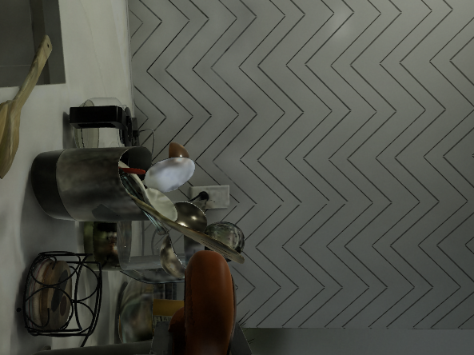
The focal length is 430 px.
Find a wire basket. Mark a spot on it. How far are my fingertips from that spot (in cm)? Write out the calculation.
Where the fingertips would meet: at (196, 348), depth ≈ 17.0 cm
Wire basket: at (29, 273), depth ≈ 58.0 cm
Ahead = object depth - fingertip depth = 58.0 - 17.0 = 41.0 cm
Right of the fingertips ≈ -20.7 cm
Down from the fingertips ≈ 7.9 cm
Distance = sqrt(ahead^2 + right^2 + down^2) = sqrt(41.0^2 + (-20.7)^2 + 7.9^2) = 46.6 cm
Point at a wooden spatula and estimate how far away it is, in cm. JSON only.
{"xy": [6, 143], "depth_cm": 52.3}
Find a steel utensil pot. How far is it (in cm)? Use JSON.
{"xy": [73, 178], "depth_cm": 59.8}
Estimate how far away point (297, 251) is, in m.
1.462
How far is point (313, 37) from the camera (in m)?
1.336
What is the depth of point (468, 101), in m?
1.333
